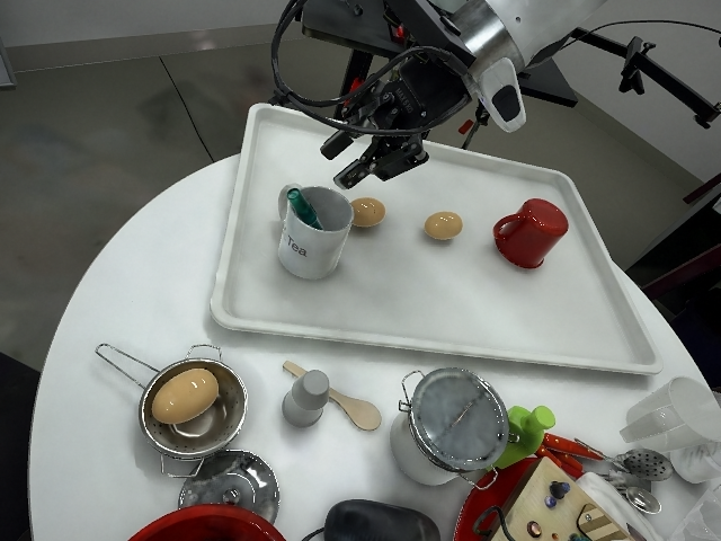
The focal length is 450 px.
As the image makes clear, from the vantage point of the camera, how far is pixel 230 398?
1.527 ft

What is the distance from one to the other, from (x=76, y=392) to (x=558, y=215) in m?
0.68

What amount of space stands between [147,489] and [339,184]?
0.36 metres

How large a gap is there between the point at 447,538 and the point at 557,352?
0.32 meters

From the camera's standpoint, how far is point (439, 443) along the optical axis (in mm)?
415

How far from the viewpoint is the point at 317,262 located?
1.876 ft

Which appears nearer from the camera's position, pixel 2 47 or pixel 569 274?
pixel 569 274

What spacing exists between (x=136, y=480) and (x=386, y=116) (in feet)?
1.41

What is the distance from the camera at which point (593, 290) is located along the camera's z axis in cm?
75.9

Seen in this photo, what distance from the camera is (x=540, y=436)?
45.5 cm

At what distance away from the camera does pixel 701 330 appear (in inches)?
55.09

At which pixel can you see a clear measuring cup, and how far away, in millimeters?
(685, 408), 599 millimeters

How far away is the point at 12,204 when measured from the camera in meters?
1.38

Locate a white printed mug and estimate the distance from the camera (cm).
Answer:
(308, 250), 55.5 cm

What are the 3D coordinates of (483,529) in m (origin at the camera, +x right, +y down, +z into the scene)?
(0.129, 0.269, 0.464)

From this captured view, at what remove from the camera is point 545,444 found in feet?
1.74

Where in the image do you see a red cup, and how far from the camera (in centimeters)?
(536, 227), 68.0 centimeters

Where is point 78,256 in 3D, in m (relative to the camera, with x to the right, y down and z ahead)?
(-0.844, -0.042, 1.332)

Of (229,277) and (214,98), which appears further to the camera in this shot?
(214,98)

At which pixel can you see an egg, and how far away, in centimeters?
[434,227], 69.3 centimeters

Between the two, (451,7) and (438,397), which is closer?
(438,397)
